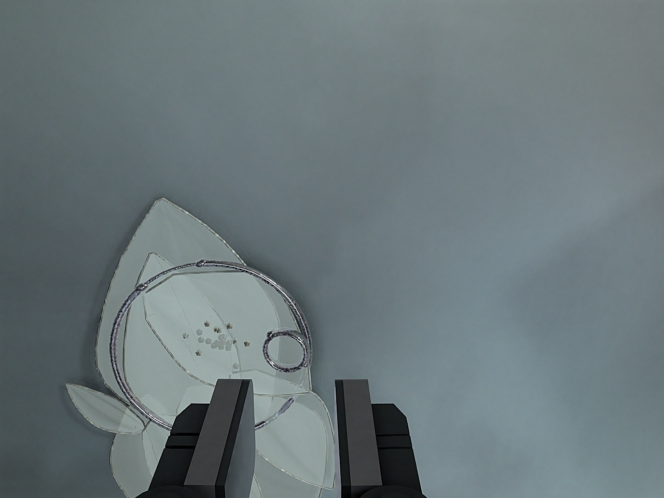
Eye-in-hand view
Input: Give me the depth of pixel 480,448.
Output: ~8.6 inches
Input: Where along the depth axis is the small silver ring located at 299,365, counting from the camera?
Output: ~7.9 inches
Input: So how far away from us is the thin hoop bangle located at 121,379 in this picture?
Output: ~8.0 inches
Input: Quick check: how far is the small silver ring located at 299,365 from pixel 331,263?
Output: ~1.1 inches
